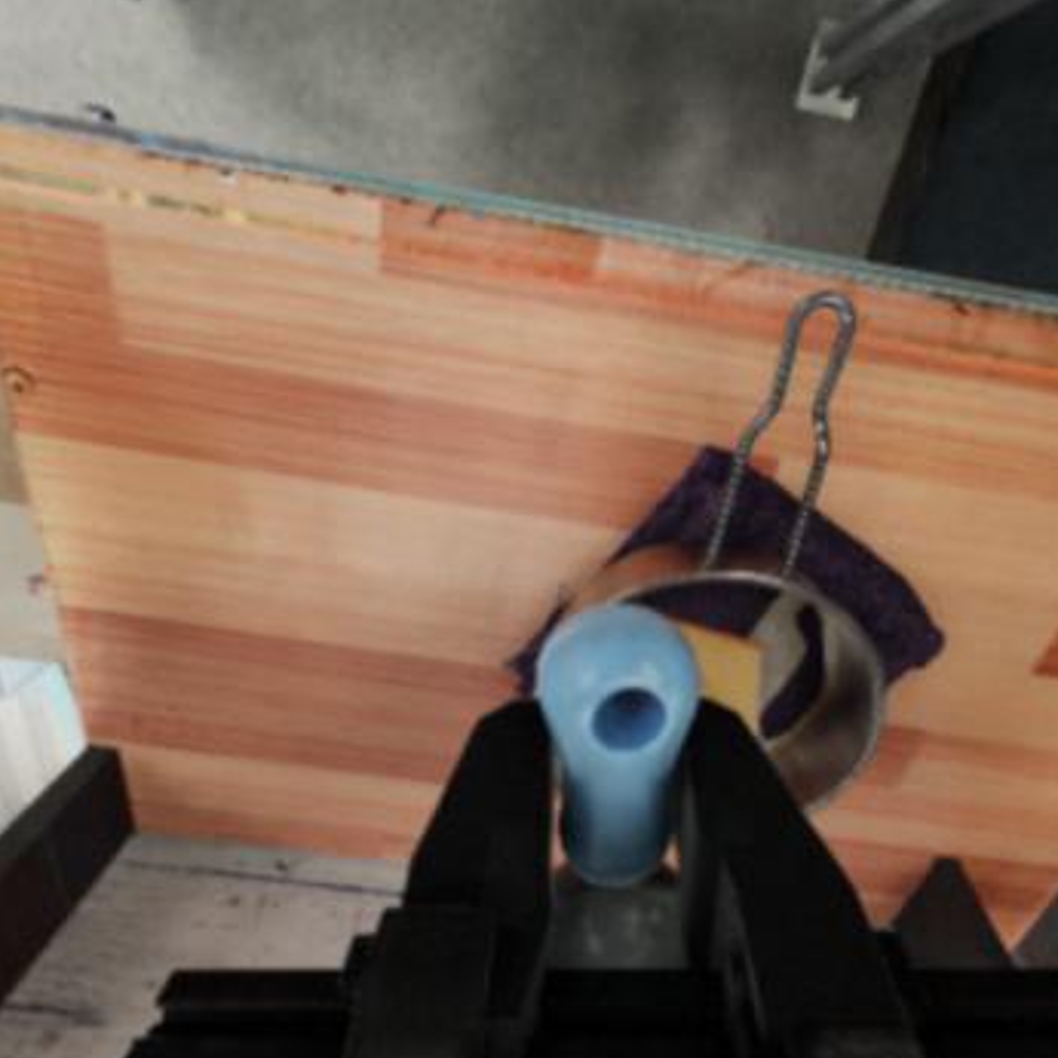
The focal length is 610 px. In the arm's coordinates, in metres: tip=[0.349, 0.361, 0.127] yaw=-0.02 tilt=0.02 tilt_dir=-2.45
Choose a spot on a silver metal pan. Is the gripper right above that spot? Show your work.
Silver metal pan: at (820, 743)
Where the gripper would land: (603, 519)
Error right in the picture: about 0.069 m
Error up in the picture: about -0.067 m
Picture right, in the arm's axes = (cos(yaw), sin(yaw)) = (cos(-0.02), sin(-0.02)) = (1.000, -0.020)
Picture up, in the arm's axes = (-sin(yaw), cos(yaw)) = (0.020, 1.000)
Move = error right * picture right + error up * picture up = 0.069 * (1.000, -0.020) + (-0.067) * (0.020, 1.000) = (0.068, -0.068) m
Target = tip + move = (0.349, 0.361) + (0.068, -0.068) = (0.417, 0.293) m
Distance to move = sqrt(0.068^2 + (-0.068)^2) = 0.096 m
Lined up (within 0.02 m)? 0.096 >= 0.02, so no
